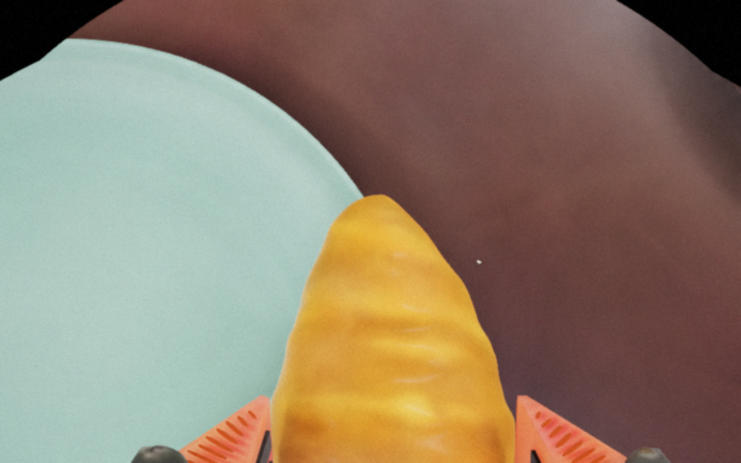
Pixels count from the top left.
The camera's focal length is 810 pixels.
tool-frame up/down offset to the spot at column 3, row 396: 0.7 in down
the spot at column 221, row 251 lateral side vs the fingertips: Left
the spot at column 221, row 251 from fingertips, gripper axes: 2.4 in to the left, 1.2 in up, 3.6 in forward
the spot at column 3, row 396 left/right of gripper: Left
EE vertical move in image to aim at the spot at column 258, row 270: Up
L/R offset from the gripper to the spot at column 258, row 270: 1.9 in to the left
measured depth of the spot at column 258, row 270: 11.6 in
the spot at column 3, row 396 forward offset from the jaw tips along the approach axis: 2.7 in
